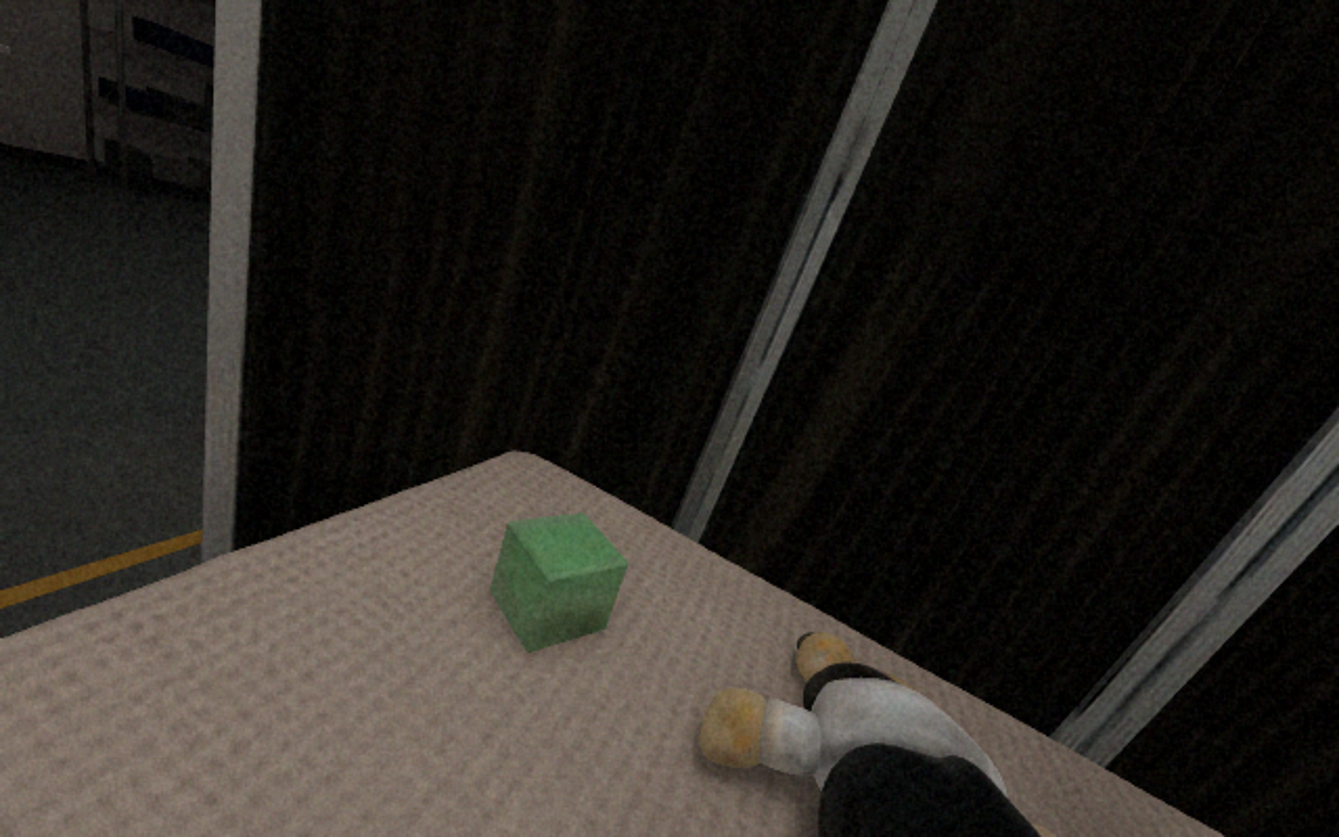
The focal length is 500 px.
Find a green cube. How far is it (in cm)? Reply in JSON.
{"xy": [540, 601], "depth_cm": 26.4}
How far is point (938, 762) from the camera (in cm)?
20.2
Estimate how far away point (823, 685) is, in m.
0.277
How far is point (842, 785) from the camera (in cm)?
20.2
